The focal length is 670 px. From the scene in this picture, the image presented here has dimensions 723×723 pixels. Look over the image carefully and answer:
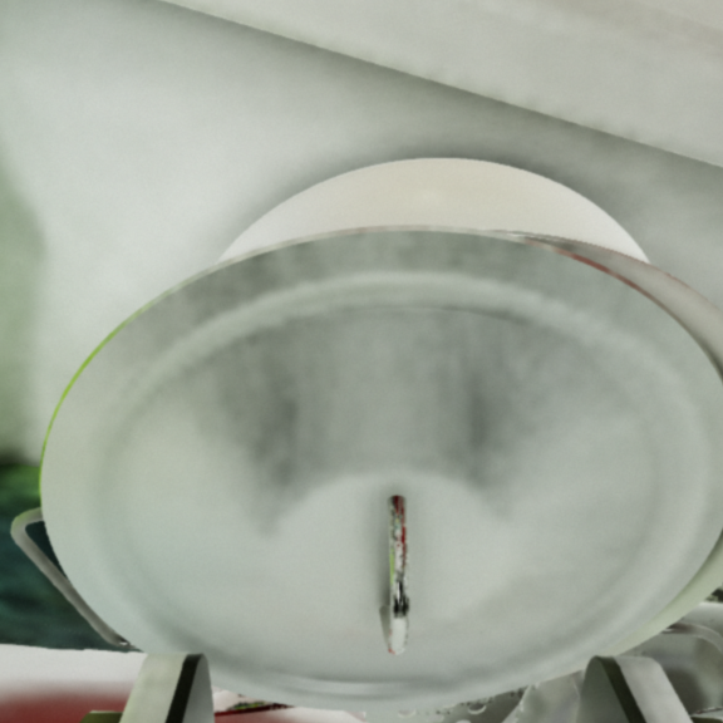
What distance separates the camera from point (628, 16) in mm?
69

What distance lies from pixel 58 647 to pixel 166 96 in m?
0.126

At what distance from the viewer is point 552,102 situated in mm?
72

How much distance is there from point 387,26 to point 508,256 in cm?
2.6

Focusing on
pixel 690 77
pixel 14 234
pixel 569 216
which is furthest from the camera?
pixel 14 234

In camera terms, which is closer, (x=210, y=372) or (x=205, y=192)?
(x=210, y=372)

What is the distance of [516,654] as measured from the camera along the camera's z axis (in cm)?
12.0

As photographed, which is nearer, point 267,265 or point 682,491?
point 267,265

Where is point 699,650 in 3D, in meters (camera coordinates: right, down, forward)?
(0.068, 0.058, 0.137)

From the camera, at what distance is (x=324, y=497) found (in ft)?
0.289

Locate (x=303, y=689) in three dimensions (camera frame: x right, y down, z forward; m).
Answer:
(-0.011, 0.059, 0.122)

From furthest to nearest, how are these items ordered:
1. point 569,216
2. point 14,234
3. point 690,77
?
point 14,234 > point 569,216 > point 690,77

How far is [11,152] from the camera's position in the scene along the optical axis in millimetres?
104

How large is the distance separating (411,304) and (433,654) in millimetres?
69

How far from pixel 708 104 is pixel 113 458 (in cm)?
8.2

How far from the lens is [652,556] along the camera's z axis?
0.105m

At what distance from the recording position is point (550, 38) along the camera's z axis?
0.068 meters

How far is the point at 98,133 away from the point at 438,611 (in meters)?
0.090

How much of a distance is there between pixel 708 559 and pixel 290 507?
6.7 centimetres

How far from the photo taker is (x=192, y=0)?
0.214 ft

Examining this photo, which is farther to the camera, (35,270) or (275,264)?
(35,270)

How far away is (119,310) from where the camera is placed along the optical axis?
0.121m

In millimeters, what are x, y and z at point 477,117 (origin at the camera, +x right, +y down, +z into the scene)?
(18, -37, 103)
